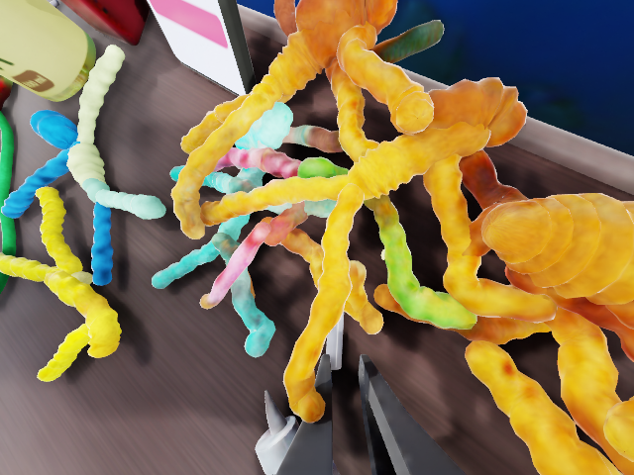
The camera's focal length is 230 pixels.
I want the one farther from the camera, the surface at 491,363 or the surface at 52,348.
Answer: the surface at 52,348
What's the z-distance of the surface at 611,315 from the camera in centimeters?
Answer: 6.4 cm
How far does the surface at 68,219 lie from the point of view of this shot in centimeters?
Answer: 16.8 cm
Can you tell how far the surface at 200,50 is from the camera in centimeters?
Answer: 13.2 cm
